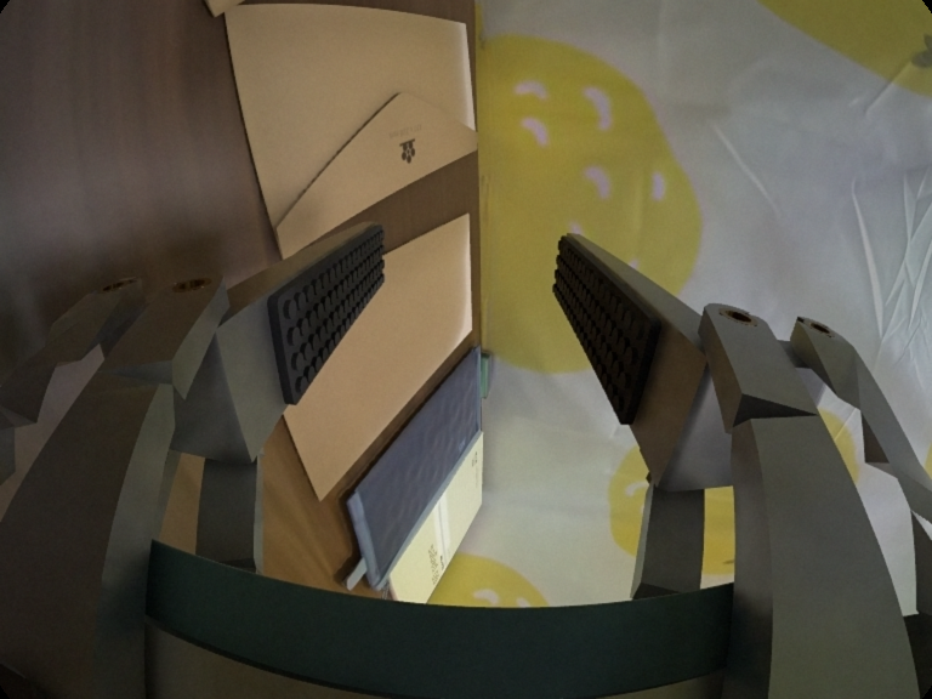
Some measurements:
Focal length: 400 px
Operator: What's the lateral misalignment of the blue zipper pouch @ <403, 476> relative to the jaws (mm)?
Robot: Left by 49 mm
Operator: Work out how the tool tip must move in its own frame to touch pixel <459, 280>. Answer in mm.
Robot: Left by 12 mm, down by 61 mm, forward by 178 mm
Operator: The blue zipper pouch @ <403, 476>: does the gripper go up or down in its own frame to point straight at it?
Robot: Down
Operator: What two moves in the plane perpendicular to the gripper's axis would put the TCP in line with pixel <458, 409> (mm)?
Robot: Left by 13 mm, down by 174 mm
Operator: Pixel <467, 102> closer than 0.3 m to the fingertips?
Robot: Yes
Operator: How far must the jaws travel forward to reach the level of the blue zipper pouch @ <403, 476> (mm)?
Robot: Roughly 76 mm
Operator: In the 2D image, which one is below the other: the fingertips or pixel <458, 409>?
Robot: Pixel <458, 409>
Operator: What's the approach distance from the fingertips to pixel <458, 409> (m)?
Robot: Roughly 0.16 m
